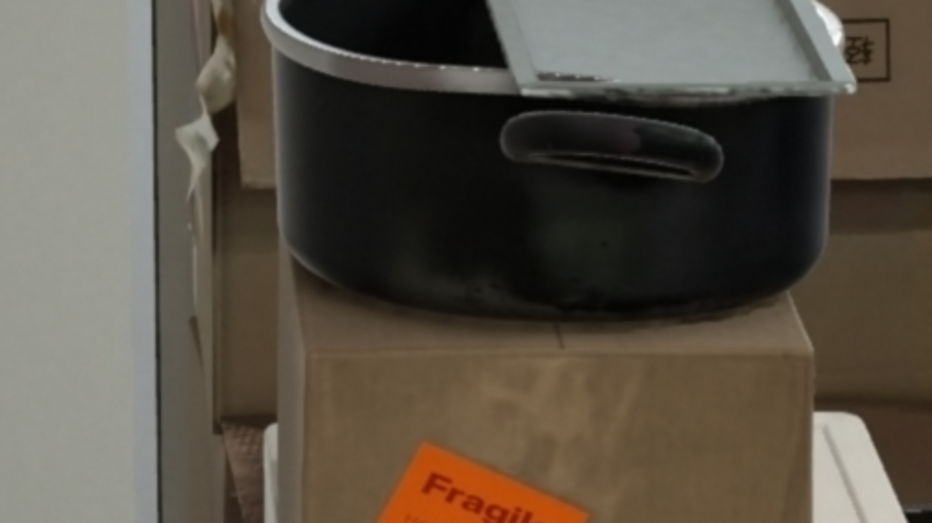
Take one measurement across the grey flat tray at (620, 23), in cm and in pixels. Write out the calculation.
True size ≈ 14.5 cm
Edges: (486, 5), (813, 5)
Size in pixels = 813 - 486 = 327 px
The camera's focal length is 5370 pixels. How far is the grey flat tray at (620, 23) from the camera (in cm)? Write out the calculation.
Distance = focal length · true size / size in pixels = 5370 · 14.5 / 327 = 238.1 cm
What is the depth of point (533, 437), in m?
2.31
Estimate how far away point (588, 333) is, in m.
2.31
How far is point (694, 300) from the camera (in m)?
2.32
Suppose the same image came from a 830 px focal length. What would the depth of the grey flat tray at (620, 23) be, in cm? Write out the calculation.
Distance = focal length · true size / size in pixels = 830 · 14.5 / 327 = 36.8 cm
